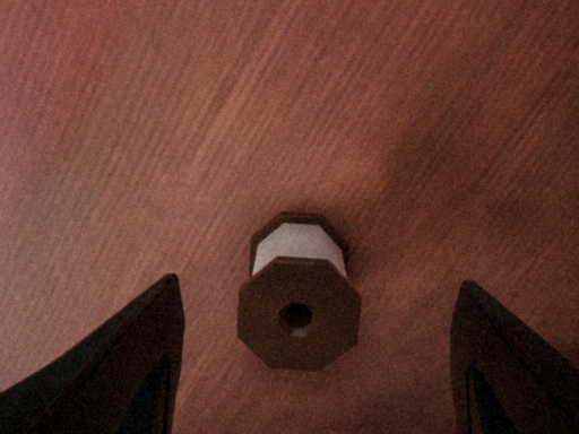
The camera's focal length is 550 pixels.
Operator: Please verify whether the lens is less than 6cm from the bobbin located at (279, 303).
Robot: no
Operator: What distance separates point (301, 224) from the camera?
Robot: 13.7cm
Operator: Give me the range from the camera to point (512, 29).
Robot: 12.6cm
Operator: Guess how far point (190, 189) is from the lens.
Robot: 13.9cm
Operator: Of point (442, 119) and point (352, 395), which is a longer way from the camera?
Robot: point (352, 395)
Operator: Any idea how far point (352, 395) is from the bobbin located at (279, 303)?
Robot: 6.0cm
Operator: Quick check: how far is point (301, 224) from point (442, 119)?
Robot: 4.2cm
